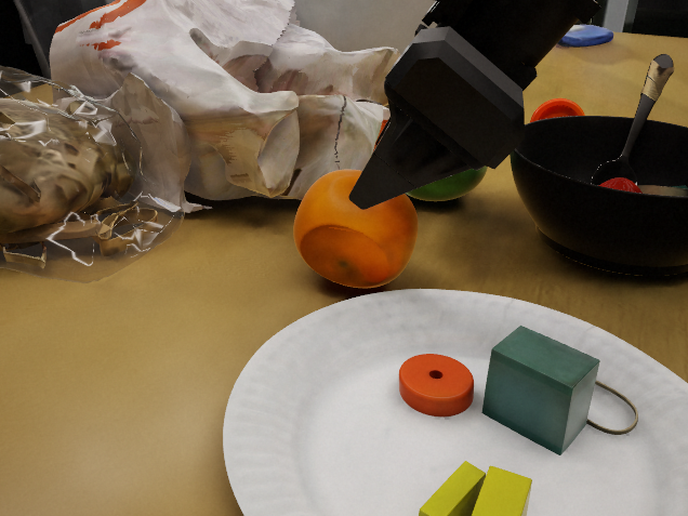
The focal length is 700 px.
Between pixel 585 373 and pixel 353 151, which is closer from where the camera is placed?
pixel 585 373

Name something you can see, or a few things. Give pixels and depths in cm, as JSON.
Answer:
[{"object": "small orange toy", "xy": [436, 392], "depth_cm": 33.1}, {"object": "dark green block", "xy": [557, 380], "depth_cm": 29.9}, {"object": "spoon", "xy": [658, 66], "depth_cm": 56.2}]

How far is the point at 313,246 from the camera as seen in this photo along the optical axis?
41.5 centimetres

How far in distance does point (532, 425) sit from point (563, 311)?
128 mm

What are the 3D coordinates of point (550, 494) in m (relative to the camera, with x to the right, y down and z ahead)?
(0.086, 0.098, 0.292)

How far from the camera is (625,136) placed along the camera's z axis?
565 mm

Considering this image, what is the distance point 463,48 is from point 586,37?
100.0 cm

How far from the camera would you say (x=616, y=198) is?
0.425 m

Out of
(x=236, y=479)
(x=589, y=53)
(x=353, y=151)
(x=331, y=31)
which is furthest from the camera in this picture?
(x=589, y=53)

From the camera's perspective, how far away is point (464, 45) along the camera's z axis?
0.304 m

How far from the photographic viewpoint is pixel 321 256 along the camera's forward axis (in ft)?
1.376

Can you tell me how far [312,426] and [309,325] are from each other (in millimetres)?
63

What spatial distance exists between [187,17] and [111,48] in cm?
7.9

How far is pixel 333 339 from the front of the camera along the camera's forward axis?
36.8cm

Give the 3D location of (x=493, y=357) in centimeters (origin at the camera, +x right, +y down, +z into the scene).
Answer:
(6.8, 4.5, 31.9)

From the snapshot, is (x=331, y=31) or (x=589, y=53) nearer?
(x=331, y=31)

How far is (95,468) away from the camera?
0.301m

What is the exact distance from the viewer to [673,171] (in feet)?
1.807
